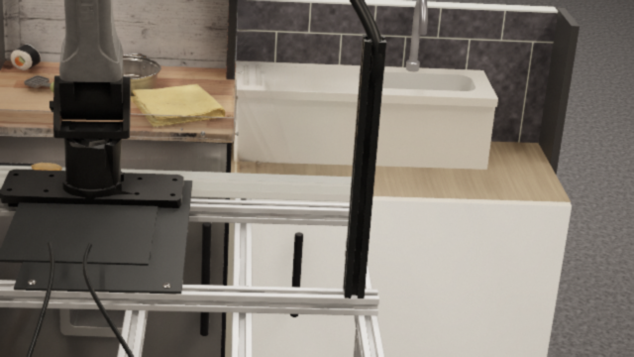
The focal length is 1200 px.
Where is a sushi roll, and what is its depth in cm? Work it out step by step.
Pixel: (30, 56)
Edge pixels: (13, 64), (37, 50)
Size in pixels = √((37 - 13)² + (64 - 50)²) = 28 px
True size ≈ 3.9 cm
Distance = focal length × true size / size in pixels = 1200 × 3.9 / 28 = 167.1 cm
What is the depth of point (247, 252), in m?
1.298
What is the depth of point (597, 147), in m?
3.123
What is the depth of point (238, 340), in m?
1.139
